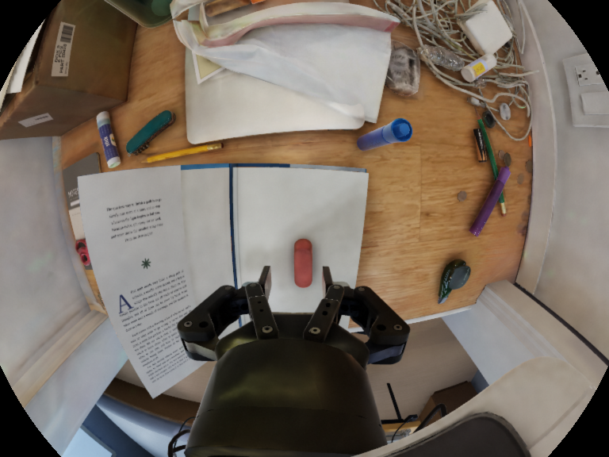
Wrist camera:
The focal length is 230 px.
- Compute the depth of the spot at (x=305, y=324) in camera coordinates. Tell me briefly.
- 5.0 in, roughly.
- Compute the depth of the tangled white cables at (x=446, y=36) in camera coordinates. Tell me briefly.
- 7.4 in, roughly.
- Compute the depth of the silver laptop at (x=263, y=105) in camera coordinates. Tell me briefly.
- 9.2 in, roughly.
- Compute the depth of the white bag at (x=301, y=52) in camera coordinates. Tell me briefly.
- 7.9 in, roughly.
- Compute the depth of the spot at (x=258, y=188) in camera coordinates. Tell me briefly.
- 9.8 in, roughly.
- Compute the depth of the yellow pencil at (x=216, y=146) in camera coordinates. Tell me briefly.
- 10.1 in, roughly.
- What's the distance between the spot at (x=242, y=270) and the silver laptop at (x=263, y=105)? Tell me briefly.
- Estimated: 7.8 in.
